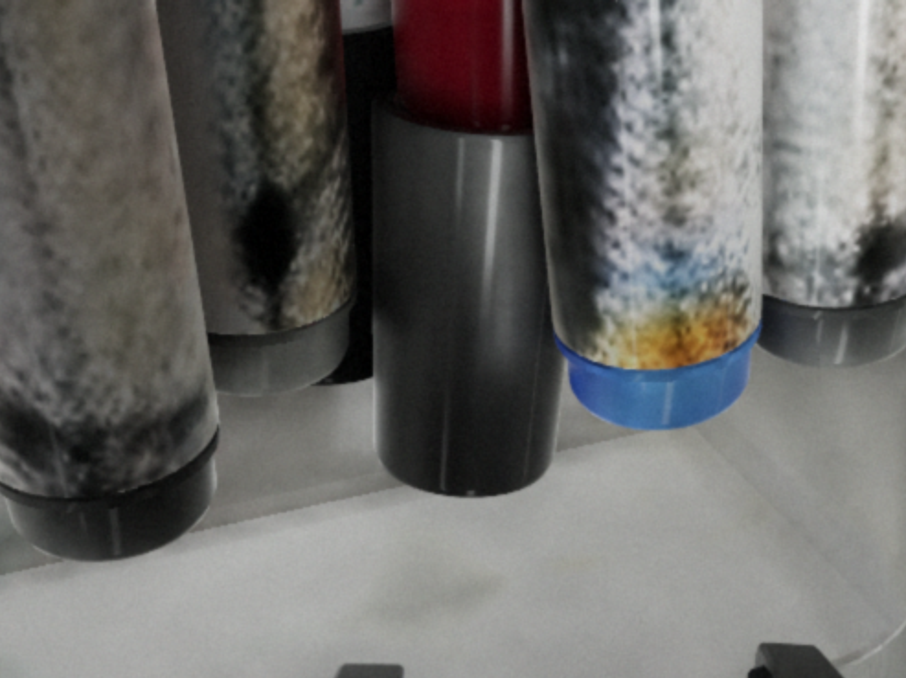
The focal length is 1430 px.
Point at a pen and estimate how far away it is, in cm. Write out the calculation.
Position in the image: (622, 109)
Edges: (542, 214), (762, 214)
Size in the image = 762 - 542 = 220 px
Real size ~ 1.4 cm
Distance = focal length * real size / size in the image = 1430 * 1.4 / 220 = 9.1 cm
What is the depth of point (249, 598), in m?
0.133
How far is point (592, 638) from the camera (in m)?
0.131
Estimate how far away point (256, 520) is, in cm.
14.1
